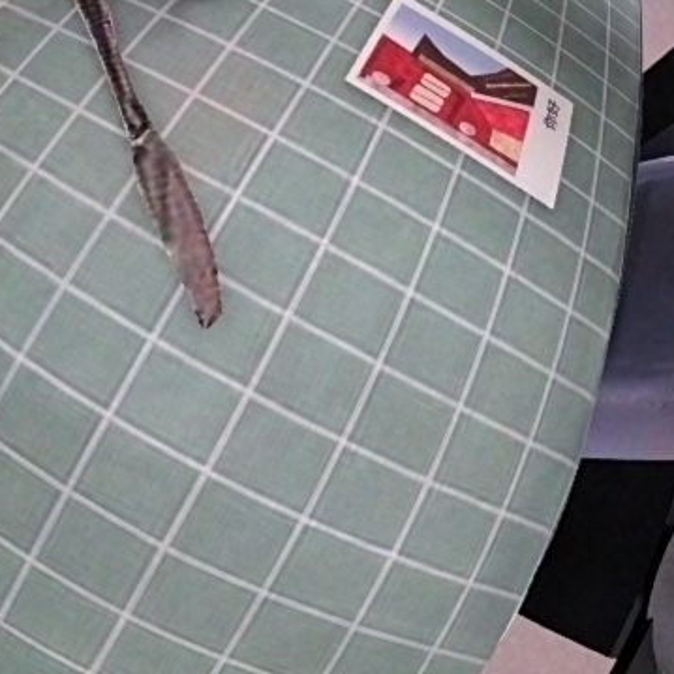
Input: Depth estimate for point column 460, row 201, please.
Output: The depth of point column 460, row 201 is 26.3 centimeters.
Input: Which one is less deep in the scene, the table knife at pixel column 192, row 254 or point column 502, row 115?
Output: The nearer to the camera, of the table knife at pixel column 192, row 254 and point column 502, row 115, is the table knife at pixel column 192, row 254.
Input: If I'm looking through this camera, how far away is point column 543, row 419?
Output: The distance from the camera to point column 543, row 419 is 26.0 centimeters.
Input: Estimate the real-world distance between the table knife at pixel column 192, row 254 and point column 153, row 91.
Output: The vector from the table knife at pixel column 192, row 254 to point column 153, row 91 has a length of 9.2 centimeters.
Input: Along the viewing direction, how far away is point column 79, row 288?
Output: From the lens, point column 79, row 288 is about 20.3 centimeters away.
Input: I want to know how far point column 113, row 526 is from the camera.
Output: Looking through the camera, point column 113, row 526 is about 19.5 centimeters away.
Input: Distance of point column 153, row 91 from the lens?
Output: Looking through the camera, point column 153, row 91 is about 22.2 centimeters away.
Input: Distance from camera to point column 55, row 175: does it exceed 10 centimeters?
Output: yes
